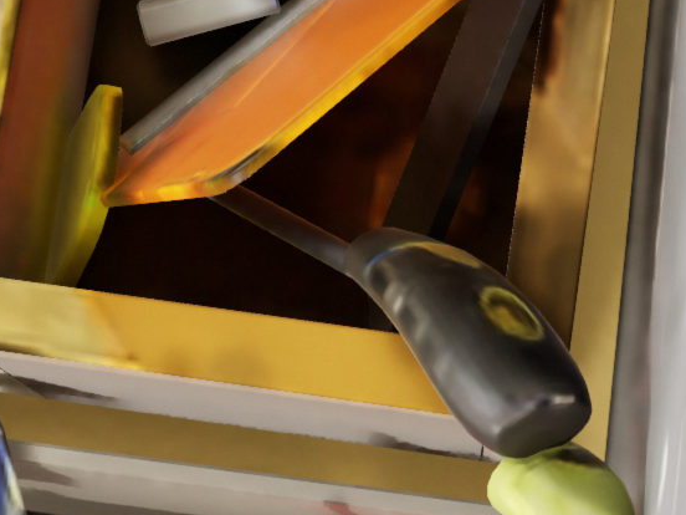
what is the distance from camera to the long grey strip near (x=164, y=115) minus the distance to the spot at (x=513, y=377)
Answer in a sentence.

Along the optical axis, the long grey strip near (x=164, y=115) is offset behind the spot at (x=513, y=377) by 4.5 inches.

what is the distance from camera to the spot at (x=216, y=241) minus the distance to the spot at (x=530, y=380)
Answer in a sentence.

Along the optical axis, the spot at (x=216, y=241) is offset behind the spot at (x=530, y=380) by 5.0 inches.

From this vantage point, how far off is the spot at (x=370, y=504)? Answer in a sentence.

Looking through the camera, the spot at (x=370, y=504) is about 20.5 inches away.

Is the separation between the spot at (x=182, y=156) and the camera under 40 inches?

yes

What's the z-distance of the spot at (x=416, y=199) from the camera? Answer in a sentence.

The distance from the camera to the spot at (x=416, y=199) is 21.1 inches.

Tell me the distance from the viewpoint to the spot at (x=144, y=220). Answer in a sentence.

Measured from the camera, the spot at (x=144, y=220) is 22.5 inches away.

Distance, the long grey strip near (x=164, y=115) to the spot at (x=530, y=380)? Answer in a sentence.

The distance from the long grey strip near (x=164, y=115) to the spot at (x=530, y=380) is 5.8 inches.

